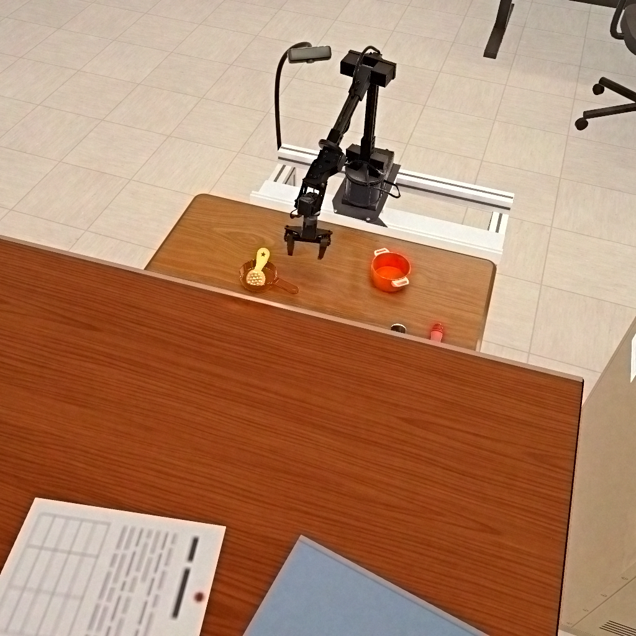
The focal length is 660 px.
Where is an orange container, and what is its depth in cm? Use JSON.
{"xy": [392, 266], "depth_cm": 151.0}
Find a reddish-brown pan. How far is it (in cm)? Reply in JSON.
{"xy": [269, 270], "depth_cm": 149.3}
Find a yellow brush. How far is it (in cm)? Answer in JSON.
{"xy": [257, 272], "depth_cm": 144.0}
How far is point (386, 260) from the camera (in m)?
1.500
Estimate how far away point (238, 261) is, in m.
1.513
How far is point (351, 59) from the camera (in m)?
1.336
